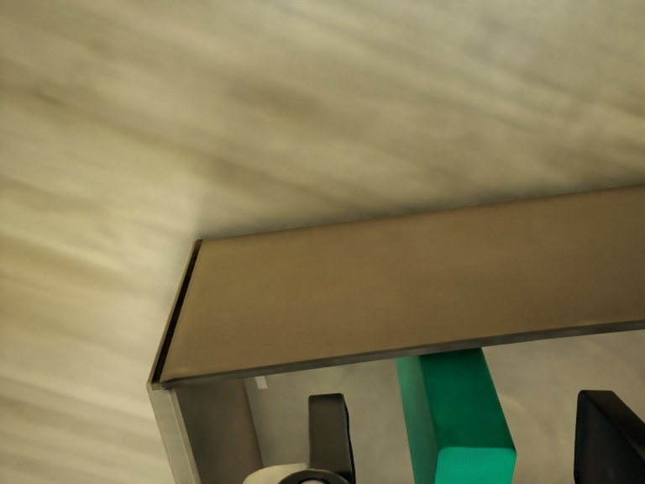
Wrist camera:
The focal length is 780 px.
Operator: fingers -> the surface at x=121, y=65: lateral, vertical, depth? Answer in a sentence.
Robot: It's 8.2 cm left, 7.7 cm up and 5.8 cm forward.
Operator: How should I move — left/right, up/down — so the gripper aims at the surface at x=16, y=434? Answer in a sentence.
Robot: Slide 13.1 cm left and 4.4 cm down.
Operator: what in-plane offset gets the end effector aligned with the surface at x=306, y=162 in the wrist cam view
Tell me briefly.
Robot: 3.3 cm left and 5.0 cm up in the gripper's frame.
